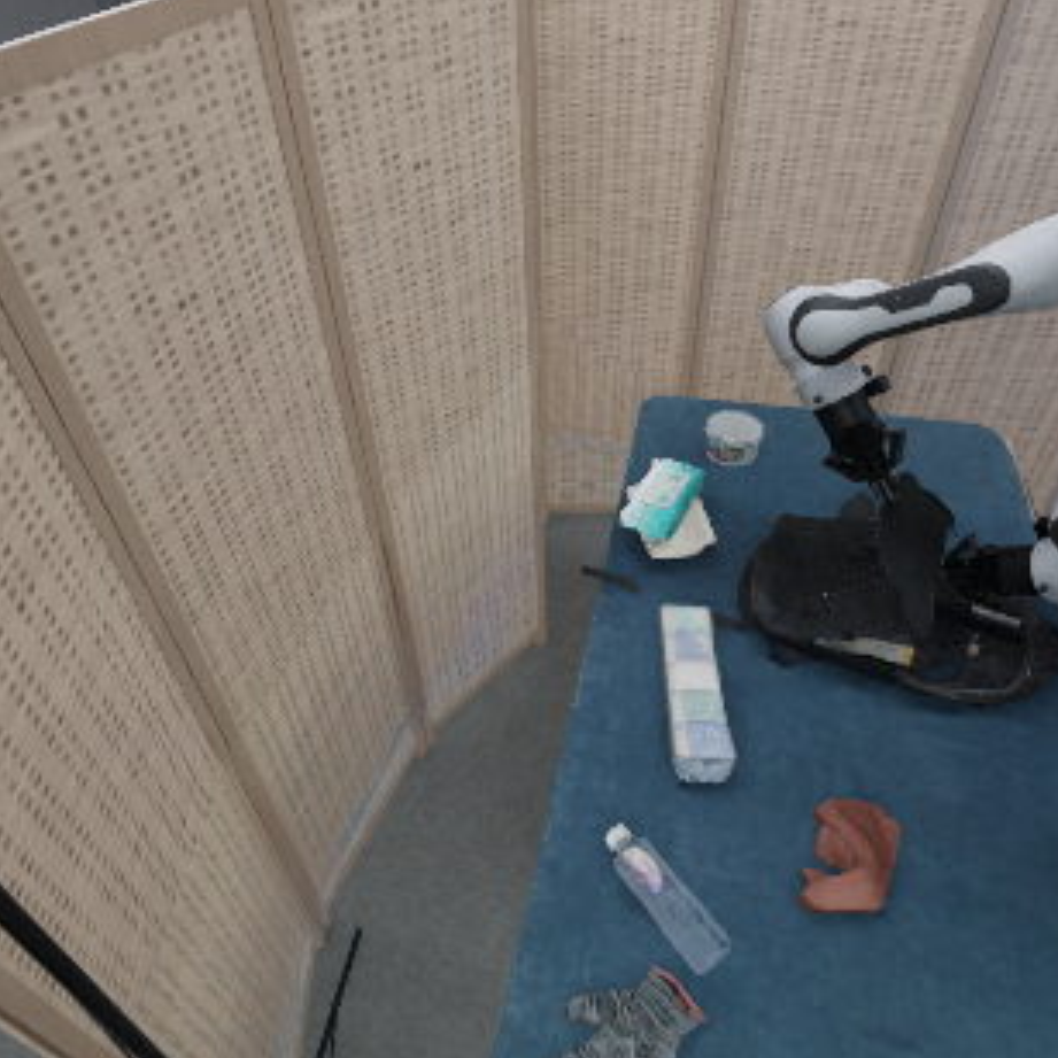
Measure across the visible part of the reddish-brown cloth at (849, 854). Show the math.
Real size ~ 15.3 cm
Edge pixels: (840, 912), (859, 799)
Size in pixels = sqrt((859 - 840)**2 + (912 - 799)**2) = 115 px
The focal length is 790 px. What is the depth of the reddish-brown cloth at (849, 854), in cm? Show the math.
Depth = focal length * real size / size in pixels = 790 * 15.3 / 115 = 105.1 cm
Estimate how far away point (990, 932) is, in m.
0.937
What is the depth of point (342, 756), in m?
1.612
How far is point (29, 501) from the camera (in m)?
0.764
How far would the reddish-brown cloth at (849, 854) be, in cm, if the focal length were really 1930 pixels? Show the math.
Depth = focal length * real size / size in pixels = 1930 * 15.3 / 115 = 256.8 cm
